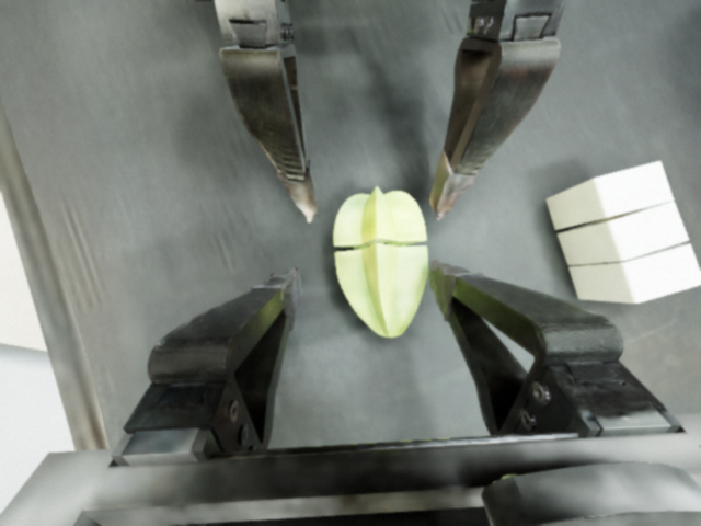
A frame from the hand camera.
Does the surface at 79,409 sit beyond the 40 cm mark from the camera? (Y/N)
N
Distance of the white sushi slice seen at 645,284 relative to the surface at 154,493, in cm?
Estimated: 20.6 cm.
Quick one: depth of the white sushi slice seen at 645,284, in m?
It's roughly 0.144 m from the lens.
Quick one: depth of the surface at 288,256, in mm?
I'd estimate 180 mm.
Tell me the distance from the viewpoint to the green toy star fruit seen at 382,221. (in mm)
Roughly 142 mm from the viewpoint.
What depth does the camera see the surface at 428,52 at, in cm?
19.1 cm.
